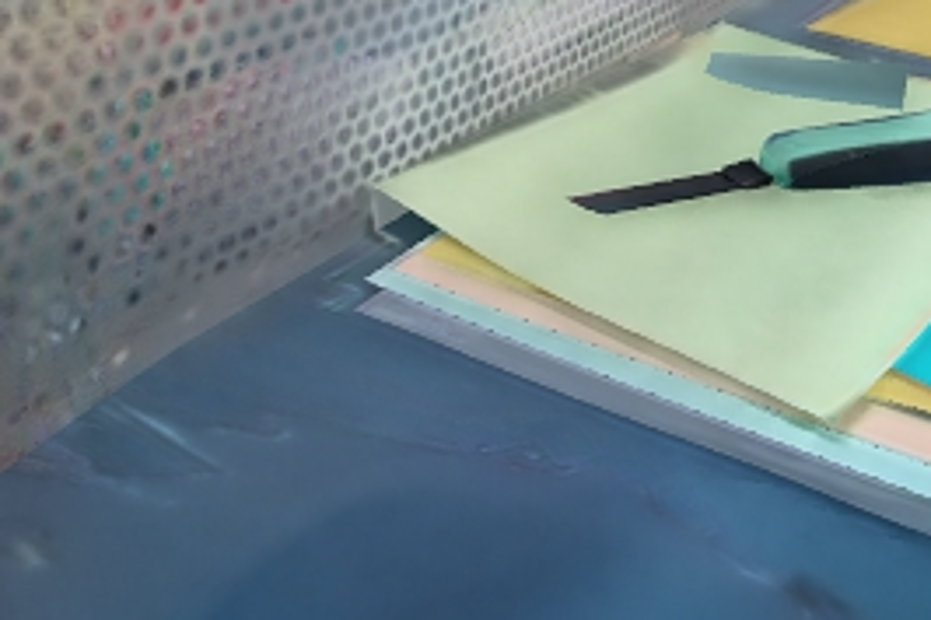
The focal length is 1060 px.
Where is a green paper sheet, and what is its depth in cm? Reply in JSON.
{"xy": [831, 274], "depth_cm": 41.4}
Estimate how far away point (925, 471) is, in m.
0.328
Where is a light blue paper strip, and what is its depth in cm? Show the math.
Location: (848, 75)
Opposite edges: (710, 62), (906, 87)
Span in pixels = √((906 − 710)² + (87 − 62)²) = 198 px
Actual span ≈ 10.2 cm
Depth = focal length × actual span ÷ span in pixels = 1060 × 10.2 ÷ 198 = 54.6 cm
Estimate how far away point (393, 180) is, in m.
0.459
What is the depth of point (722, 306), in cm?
39.5
